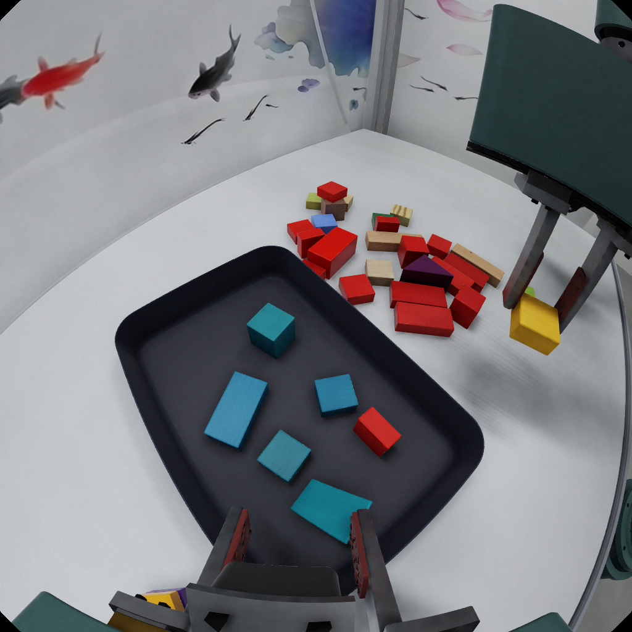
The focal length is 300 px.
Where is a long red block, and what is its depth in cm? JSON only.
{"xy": [338, 247], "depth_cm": 31.6}
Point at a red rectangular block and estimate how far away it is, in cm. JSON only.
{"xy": [414, 293], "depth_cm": 29.7}
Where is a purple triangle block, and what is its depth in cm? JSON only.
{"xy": [413, 273], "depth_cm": 30.0}
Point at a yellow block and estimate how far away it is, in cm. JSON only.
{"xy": [544, 332], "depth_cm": 13.1}
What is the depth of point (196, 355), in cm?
25.6
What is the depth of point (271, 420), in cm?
22.3
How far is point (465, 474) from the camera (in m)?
0.166
